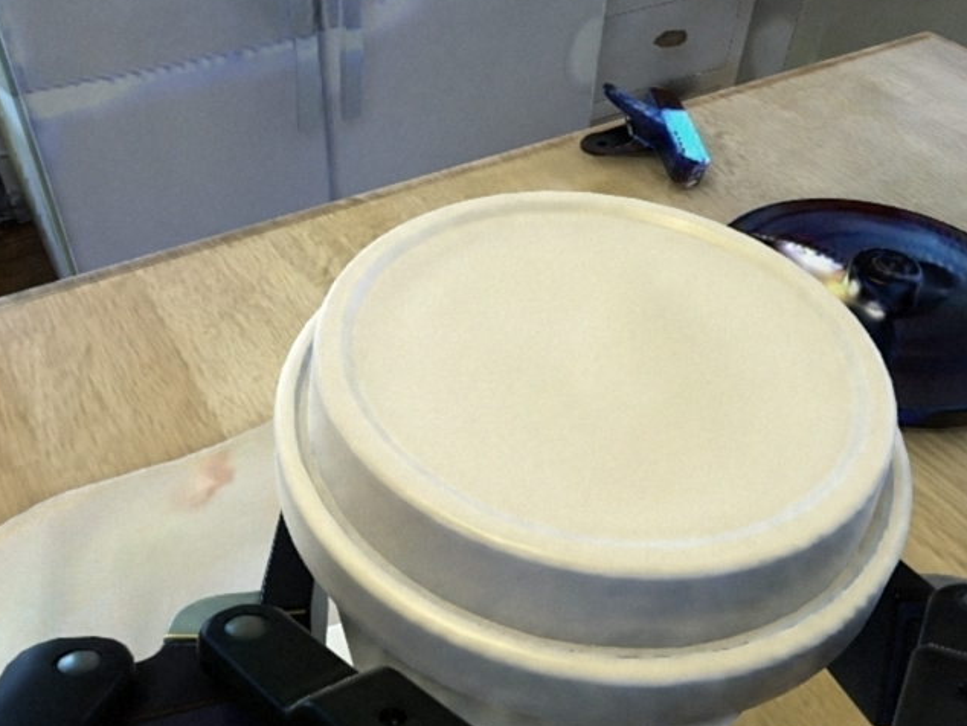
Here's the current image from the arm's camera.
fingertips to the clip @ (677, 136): right by 0.13 metres; up by 0.06 metres; forward by 0.35 metres
